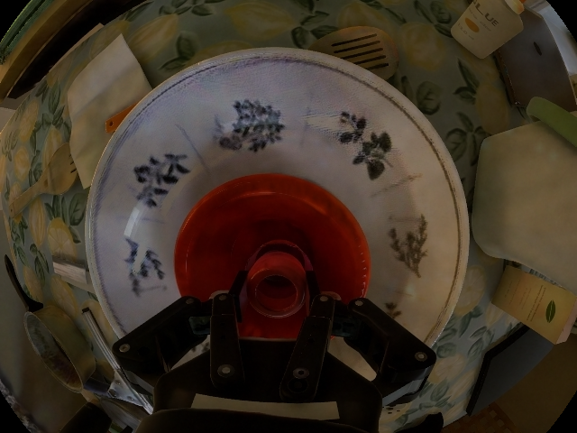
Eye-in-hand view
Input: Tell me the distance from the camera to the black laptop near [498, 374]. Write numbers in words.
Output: two hundred thirty-nine millimetres
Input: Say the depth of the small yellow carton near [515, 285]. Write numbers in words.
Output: two hundred one millimetres
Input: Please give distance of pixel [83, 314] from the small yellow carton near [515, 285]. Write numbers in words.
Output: six hundred fourteen millimetres
